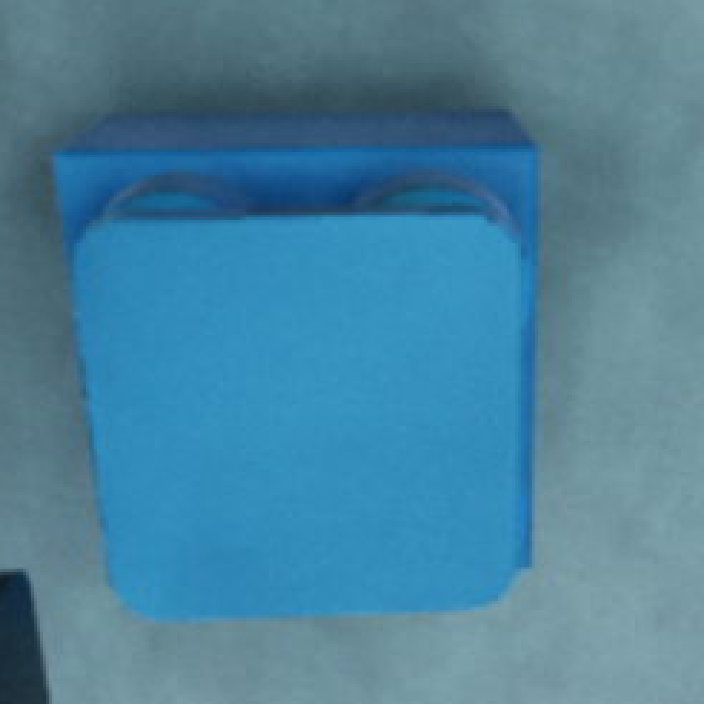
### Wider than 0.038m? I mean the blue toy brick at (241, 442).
yes

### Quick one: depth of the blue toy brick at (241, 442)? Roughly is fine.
about 0.16m

